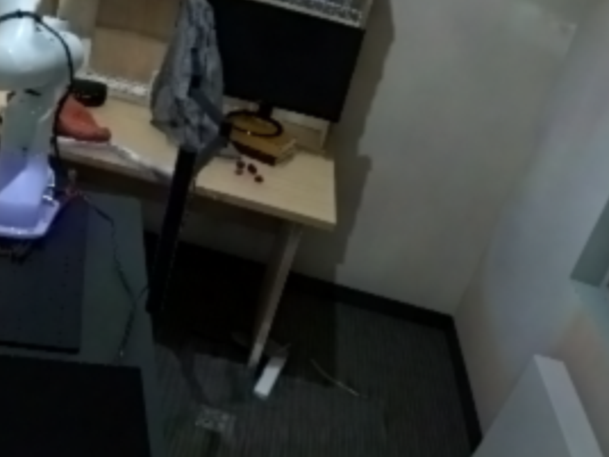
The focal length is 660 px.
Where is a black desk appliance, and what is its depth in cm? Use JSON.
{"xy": [267, 62], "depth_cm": 207.0}
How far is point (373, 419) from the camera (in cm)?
232.9
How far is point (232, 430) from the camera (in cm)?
210.7
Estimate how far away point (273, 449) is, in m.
2.08
